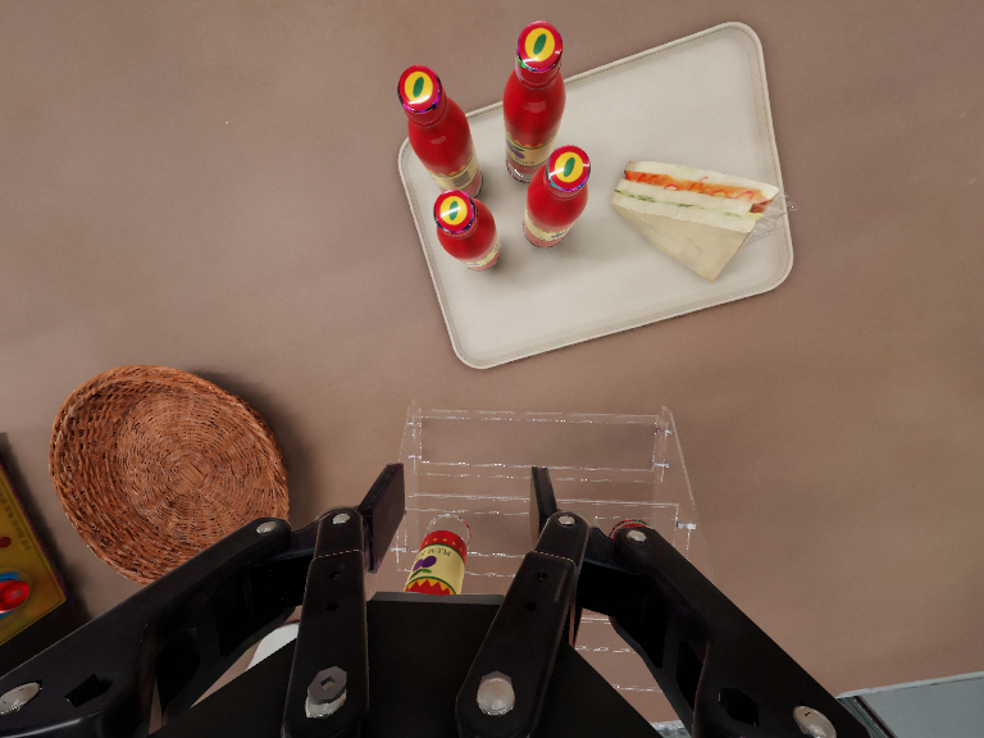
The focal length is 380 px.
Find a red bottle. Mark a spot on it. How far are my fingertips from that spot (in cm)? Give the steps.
Where the fingertips would meet: pixel (466, 484), depth ≈ 15.9 cm
Red bottle: pixel (454, 533), depth ≈ 37.5 cm
Ahead = object depth - fingertip depth = 37.5 - 15.9 = 21.6 cm
Right of the fingertips ≈ -2.7 cm
Down from the fingertips ≈ 11.5 cm
Total distance = sqrt(ahead^2 + right^2 + down^2) = sqrt(21.6^2 + (-2.7)^2 + 11.5^2) = 24.6 cm
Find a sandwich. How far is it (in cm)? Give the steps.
Location: (666, 215)
Edges: (668, 254), (721, 173)
Apparent size = sqrt((721 - 668)^2 + (254 - 173)^2) = 97 px
Actual size ≈ 9.0 cm
Depth = focal length * actual size / apparent size = 380 * 9.0 / 97 = 35.3 cm
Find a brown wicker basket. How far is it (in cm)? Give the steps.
Location: (231, 516)
Edges: (62, 507), (261, 414)
Apparent size = sqrt((261 - 62)^2 + (507 - 414)^2) = 220 px
Actual size ≈ 26.5 cm
Depth = focal length * actual size / apparent size = 380 * 26.5 / 220 = 45.8 cm
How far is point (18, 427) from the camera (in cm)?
50.9
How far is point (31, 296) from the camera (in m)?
0.474
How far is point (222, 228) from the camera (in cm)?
44.5
